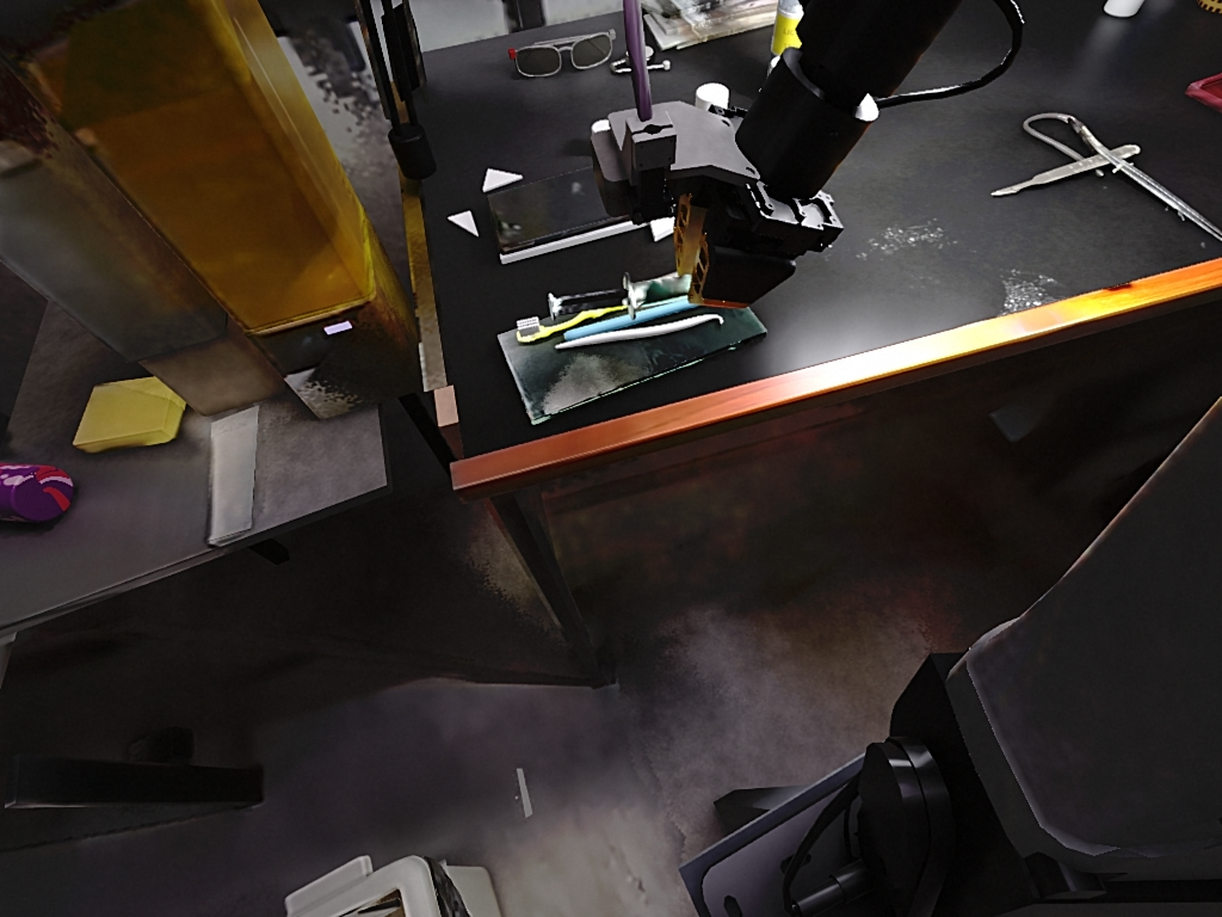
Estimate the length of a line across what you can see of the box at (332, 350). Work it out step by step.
Real size ≈ 19.6 cm
Edge pixels: (292, 388), (403, 287)
Apparent size = √((403 - 292)² + (388 - 287)²) = 150 px
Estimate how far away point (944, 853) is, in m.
0.16
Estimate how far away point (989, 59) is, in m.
0.63
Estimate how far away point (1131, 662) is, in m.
0.11
